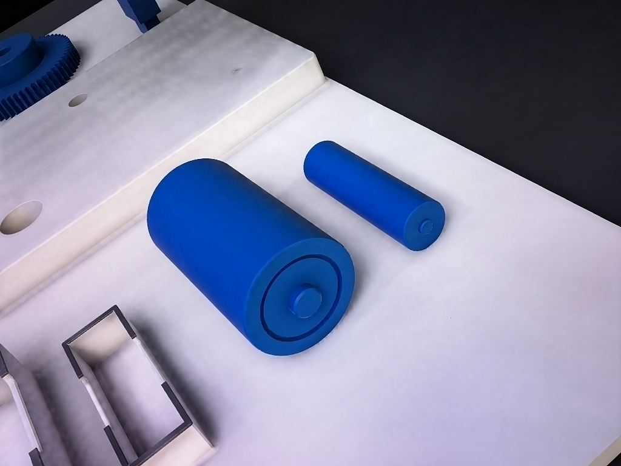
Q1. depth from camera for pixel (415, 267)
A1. That's 19.6 centimetres.

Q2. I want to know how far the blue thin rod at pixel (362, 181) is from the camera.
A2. 20.6 centimetres, roughly.

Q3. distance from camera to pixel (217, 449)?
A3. It's 17.8 centimetres away.

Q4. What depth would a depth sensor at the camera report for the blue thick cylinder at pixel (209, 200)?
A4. The blue thick cylinder at pixel (209, 200) sits about 19.3 centimetres away.

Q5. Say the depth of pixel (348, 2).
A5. Depth: 33.4 centimetres.

